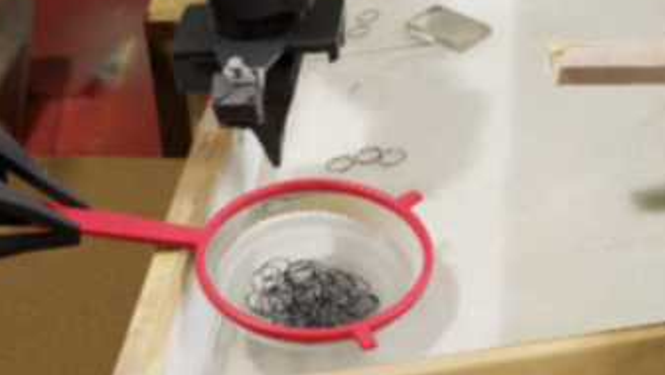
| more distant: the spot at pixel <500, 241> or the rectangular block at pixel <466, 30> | The rectangular block at pixel <466, 30> |
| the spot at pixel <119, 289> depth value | 48.9in |
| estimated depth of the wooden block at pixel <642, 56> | 33.5in |
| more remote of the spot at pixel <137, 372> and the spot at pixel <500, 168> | The spot at pixel <500, 168> |
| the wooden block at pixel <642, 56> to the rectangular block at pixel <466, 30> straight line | 12.2in |
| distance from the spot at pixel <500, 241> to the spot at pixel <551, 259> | 1.6in |
